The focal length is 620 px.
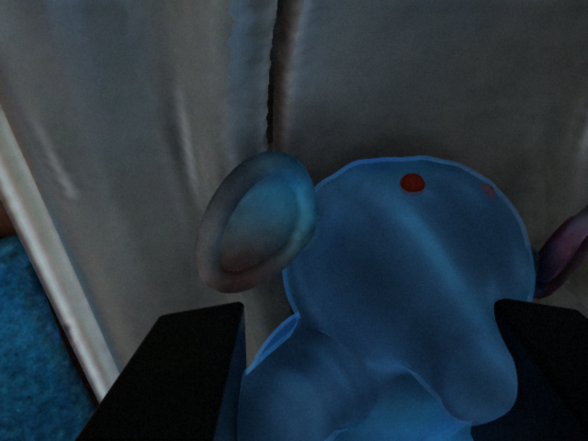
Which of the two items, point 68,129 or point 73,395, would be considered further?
point 73,395

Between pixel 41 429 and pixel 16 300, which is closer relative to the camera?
pixel 16 300

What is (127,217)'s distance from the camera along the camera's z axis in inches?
4.97

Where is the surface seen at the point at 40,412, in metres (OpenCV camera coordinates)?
(-0.092, 0.069, 0.226)

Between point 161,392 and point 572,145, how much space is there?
11.7 centimetres

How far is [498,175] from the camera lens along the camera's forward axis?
0.479 ft

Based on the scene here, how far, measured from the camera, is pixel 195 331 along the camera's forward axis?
81 millimetres

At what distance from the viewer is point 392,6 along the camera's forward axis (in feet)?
0.311

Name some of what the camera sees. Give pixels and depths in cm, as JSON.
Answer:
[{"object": "blue plush toy", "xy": [452, 247], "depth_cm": 8.6}]

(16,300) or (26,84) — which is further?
(16,300)

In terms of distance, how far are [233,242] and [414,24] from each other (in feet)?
0.154

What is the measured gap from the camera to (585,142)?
146mm

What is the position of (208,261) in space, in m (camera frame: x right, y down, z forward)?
(-0.011, 0.005, 0.082)

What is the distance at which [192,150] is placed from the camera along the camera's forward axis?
120 millimetres

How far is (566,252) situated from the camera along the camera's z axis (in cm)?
9.9

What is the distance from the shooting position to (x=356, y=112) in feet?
0.373

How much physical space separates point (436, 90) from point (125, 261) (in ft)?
0.238

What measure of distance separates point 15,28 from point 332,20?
4.5 cm
